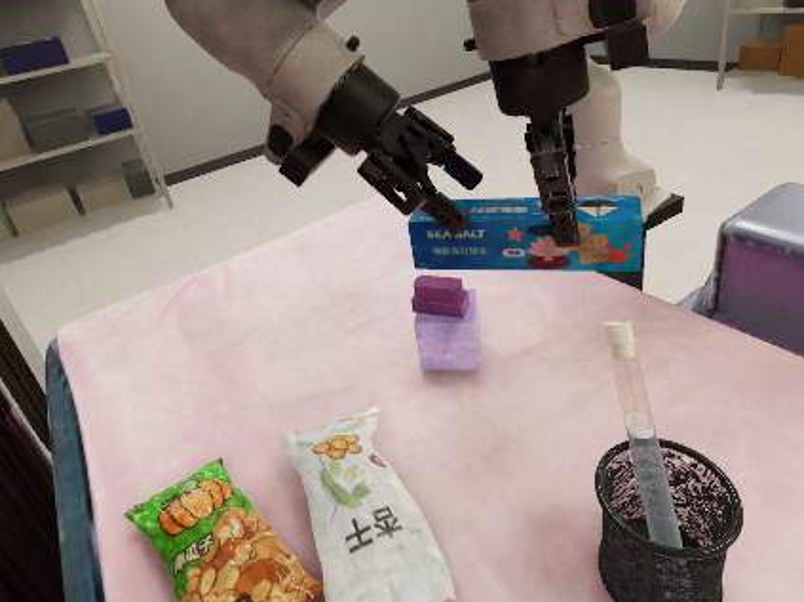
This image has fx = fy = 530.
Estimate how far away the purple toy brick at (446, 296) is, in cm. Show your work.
Physical span ≈ 6.3 cm
Opposite edges: (414, 292), (469, 299)
Span in pixels = √((469 − 414)² + (299 − 292)²) = 55 px
Depth = focal length × physical span / span in pixels = 530 × 6.3 / 55 = 60.7 cm
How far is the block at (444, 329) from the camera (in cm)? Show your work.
Physical span ≈ 7.8 cm
Opposite edges: (414, 329), (480, 329)
Span in pixels = 480 − 414 = 66 px
Depth = focal length × physical span / span in pixels = 530 × 7.8 / 66 = 62.6 cm
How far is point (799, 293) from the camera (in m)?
0.734
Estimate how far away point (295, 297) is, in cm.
84.4
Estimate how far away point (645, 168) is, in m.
0.856
